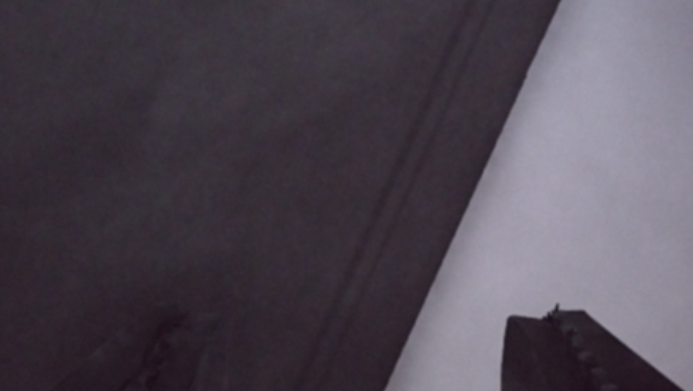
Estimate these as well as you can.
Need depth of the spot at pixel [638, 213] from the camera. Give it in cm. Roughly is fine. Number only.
19
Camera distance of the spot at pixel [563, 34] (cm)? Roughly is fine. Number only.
17
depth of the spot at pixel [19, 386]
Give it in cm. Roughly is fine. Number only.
14
